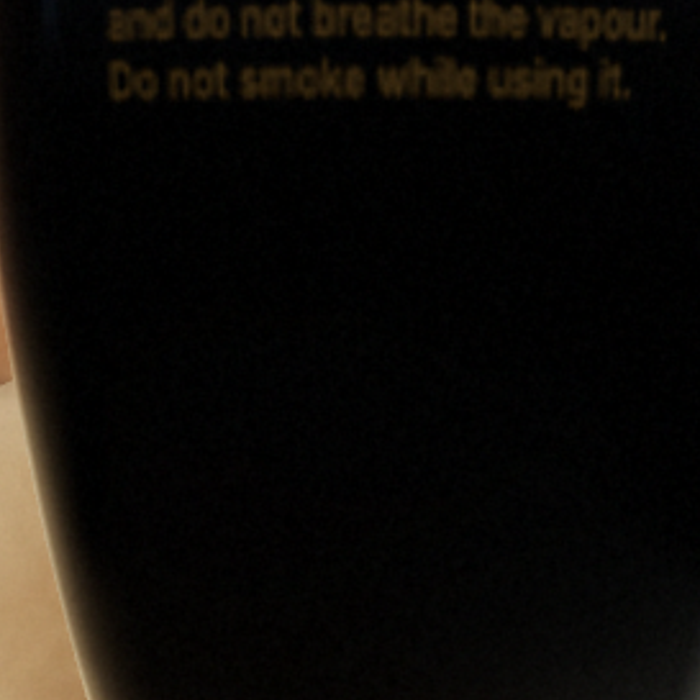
I'd like the distance from the camera to point 662,273. Give it in inches. Round it.
3 inches.
What's the distance between point 296,334 and point 96,39 (inches)? Round it.
1 inch.
What's the camera's distance to point 383,529 (inches)? Round it.
3 inches.
